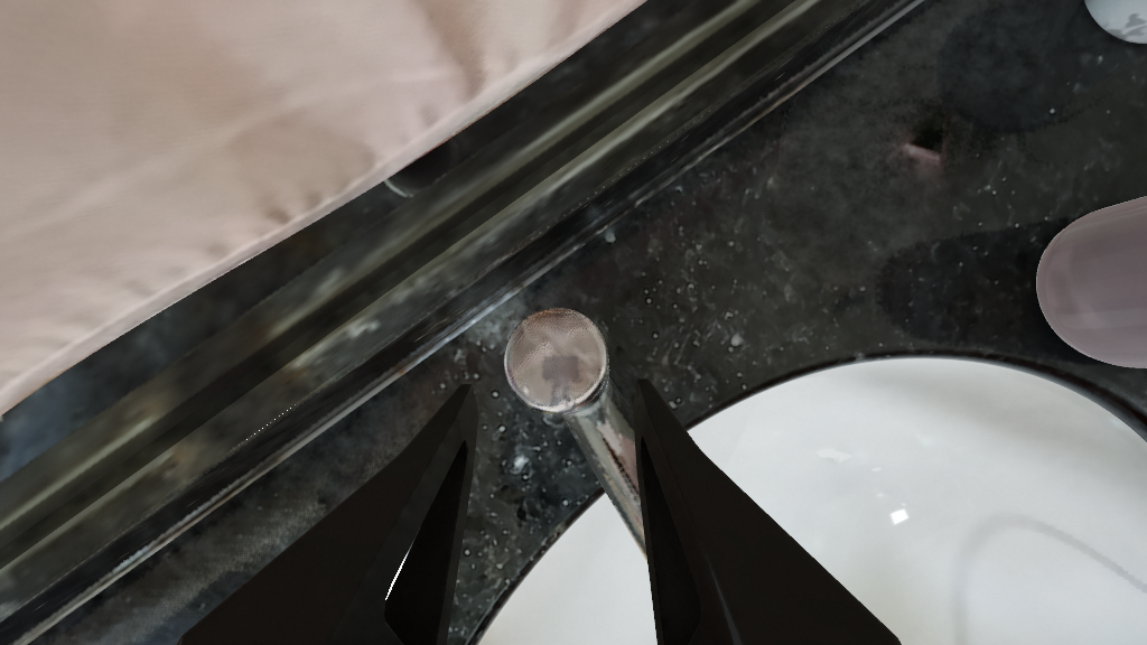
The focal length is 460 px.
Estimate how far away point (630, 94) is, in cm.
15.6
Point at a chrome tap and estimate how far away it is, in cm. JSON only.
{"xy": [557, 363], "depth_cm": 13.3}
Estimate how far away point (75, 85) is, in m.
0.046
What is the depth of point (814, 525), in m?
0.353
